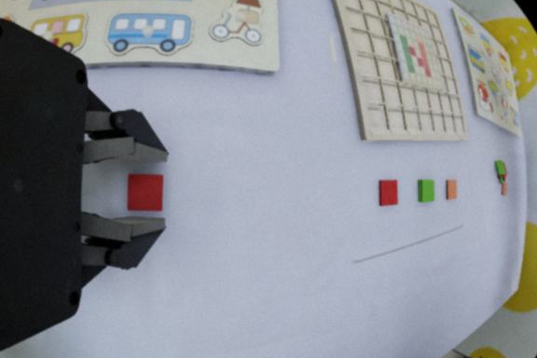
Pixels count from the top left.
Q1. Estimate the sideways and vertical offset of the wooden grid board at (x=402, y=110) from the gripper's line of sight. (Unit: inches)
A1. right: 8; up: 4

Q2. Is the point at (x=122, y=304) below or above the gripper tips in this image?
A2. below

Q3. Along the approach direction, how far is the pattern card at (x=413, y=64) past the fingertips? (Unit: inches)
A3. 5

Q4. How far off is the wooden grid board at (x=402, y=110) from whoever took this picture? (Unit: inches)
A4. 10

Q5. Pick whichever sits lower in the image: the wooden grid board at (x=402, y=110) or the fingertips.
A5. the fingertips

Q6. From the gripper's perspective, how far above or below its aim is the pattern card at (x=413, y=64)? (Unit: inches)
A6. up: 6

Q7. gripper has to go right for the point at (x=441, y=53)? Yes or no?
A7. yes

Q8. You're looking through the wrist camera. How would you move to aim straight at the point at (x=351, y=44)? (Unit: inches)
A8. right: 6; up: 6

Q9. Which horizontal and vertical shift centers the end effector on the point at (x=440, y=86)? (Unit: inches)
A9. right: 11; up: 6

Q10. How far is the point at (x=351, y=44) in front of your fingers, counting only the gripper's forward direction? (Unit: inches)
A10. 4

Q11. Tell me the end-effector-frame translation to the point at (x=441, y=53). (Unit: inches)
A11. right: 12; up: 8; forward: 7

